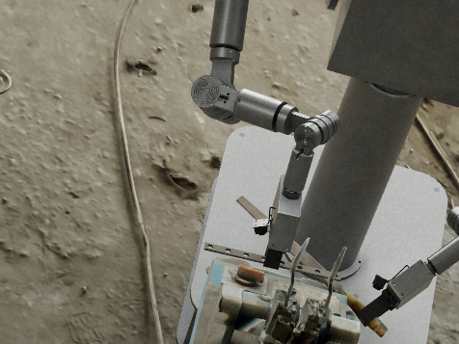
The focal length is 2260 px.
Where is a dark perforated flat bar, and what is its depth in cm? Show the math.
Pixel: (222, 250)
Opposite edges: (204, 246), (261, 259)
Size in the image = √((261 − 204)² + (259 − 246)²) = 58 px
True size ≈ 11.4 cm
Distance = focal length × true size ÷ size in the image = 2260 × 11.4 ÷ 58 = 444.2 cm
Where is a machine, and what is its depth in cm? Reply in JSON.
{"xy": [308, 340], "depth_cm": 422.5}
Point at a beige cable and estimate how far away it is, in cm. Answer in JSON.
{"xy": [157, 319], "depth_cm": 536.9}
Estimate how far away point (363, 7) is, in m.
4.427
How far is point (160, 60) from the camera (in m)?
5.935
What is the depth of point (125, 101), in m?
5.812
